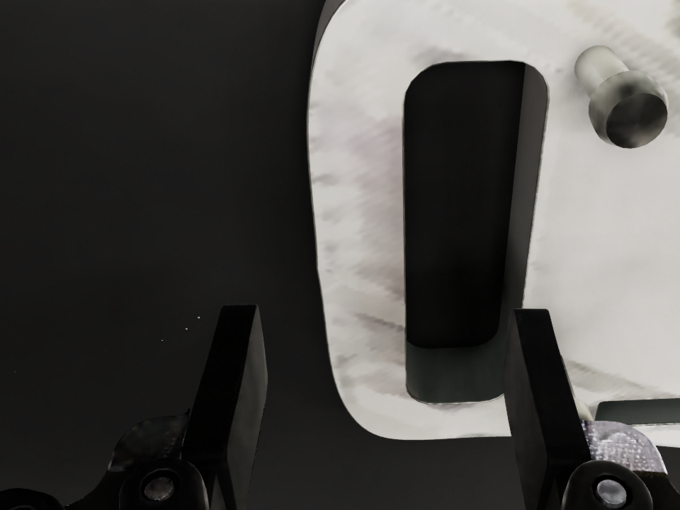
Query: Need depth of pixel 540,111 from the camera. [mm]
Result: 137
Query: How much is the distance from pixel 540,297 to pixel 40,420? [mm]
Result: 163
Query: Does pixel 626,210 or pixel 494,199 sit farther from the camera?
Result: pixel 494,199
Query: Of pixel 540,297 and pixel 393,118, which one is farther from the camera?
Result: pixel 540,297
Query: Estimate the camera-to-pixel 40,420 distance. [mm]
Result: 225
